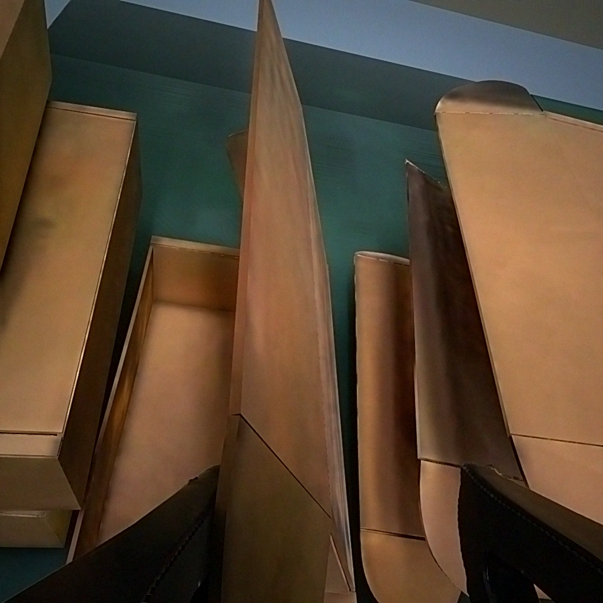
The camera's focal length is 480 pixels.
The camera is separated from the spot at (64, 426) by 15.0 centimeters.
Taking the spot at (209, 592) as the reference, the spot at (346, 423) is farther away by 24.5 centimeters.
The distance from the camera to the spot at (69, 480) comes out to 16.2 centimeters.
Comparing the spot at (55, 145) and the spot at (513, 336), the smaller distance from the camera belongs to the spot at (513, 336).
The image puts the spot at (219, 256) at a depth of 29.4 centimeters.
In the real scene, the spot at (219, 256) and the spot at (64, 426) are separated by 16.0 centimeters, point to point.
